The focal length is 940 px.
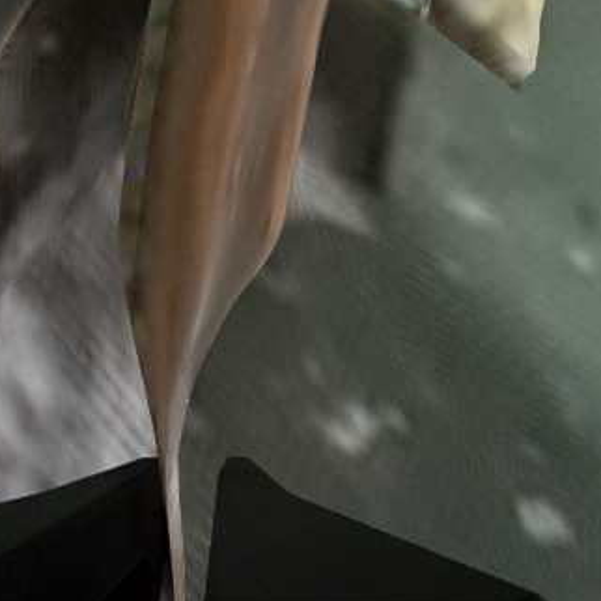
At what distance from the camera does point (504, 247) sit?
0.21 metres

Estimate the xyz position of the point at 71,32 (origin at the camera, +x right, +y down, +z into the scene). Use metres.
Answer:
(-0.047, -0.055, 0.190)

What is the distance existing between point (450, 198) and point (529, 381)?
45 millimetres

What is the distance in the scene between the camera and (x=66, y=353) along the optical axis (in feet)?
0.65

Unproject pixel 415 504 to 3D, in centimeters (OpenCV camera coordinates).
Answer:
(2.5, 4.4, 20.7)

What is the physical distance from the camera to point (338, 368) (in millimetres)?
212

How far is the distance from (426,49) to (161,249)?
130 mm

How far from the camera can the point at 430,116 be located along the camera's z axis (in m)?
0.22

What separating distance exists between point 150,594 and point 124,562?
17mm

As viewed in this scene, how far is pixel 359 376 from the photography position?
0.21 meters

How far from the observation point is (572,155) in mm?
207

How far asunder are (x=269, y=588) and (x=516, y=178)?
0.17m

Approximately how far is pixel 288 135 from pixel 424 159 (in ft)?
0.18

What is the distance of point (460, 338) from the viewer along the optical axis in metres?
0.22

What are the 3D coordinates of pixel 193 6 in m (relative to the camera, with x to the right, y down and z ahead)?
(-0.011, -0.031, 0.099)

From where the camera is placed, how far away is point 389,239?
22.0cm

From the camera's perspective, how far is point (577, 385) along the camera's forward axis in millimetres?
209

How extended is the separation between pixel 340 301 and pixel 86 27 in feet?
0.27
